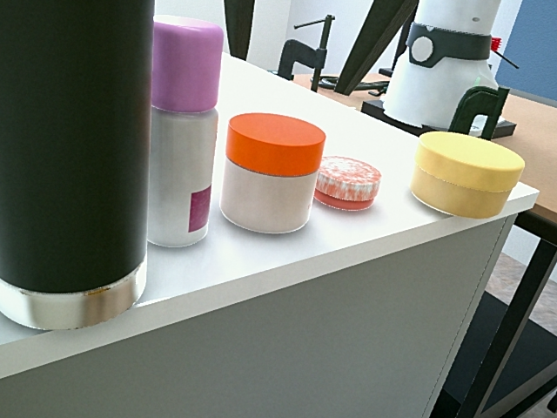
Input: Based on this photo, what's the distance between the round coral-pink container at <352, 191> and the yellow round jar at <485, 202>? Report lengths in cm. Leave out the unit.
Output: 9.7
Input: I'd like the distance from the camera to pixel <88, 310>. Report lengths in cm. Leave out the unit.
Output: 18.8
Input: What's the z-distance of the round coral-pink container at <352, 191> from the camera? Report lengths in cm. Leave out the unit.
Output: 31.7
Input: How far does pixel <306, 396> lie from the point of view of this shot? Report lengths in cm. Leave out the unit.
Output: 35.6
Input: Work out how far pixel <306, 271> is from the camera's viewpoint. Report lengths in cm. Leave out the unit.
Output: 27.7
